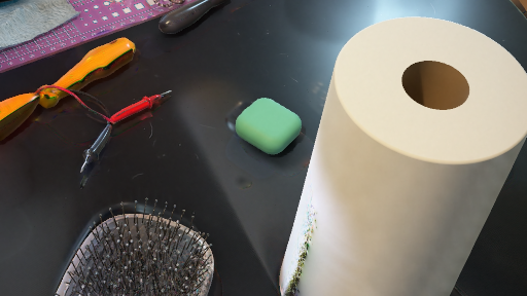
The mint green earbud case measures two inches across.
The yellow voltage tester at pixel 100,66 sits thirty-seven inches from the camera.
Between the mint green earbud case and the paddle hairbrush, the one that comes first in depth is the paddle hairbrush.
